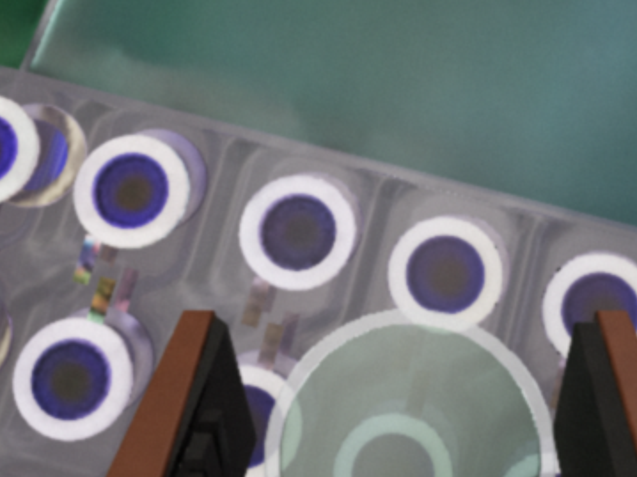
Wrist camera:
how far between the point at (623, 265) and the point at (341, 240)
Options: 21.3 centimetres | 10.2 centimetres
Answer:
10.2 centimetres
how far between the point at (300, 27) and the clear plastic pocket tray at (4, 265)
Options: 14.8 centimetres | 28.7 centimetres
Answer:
14.8 centimetres
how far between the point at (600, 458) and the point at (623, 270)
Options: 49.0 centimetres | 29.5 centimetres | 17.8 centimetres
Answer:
17.8 centimetres
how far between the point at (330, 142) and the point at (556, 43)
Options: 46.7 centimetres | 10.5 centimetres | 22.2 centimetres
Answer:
10.5 centimetres
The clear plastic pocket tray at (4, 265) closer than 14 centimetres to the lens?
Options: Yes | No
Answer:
No
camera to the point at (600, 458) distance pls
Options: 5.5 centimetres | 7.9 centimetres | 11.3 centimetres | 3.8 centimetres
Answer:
7.9 centimetres
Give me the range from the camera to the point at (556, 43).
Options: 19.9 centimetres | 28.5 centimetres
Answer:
28.5 centimetres
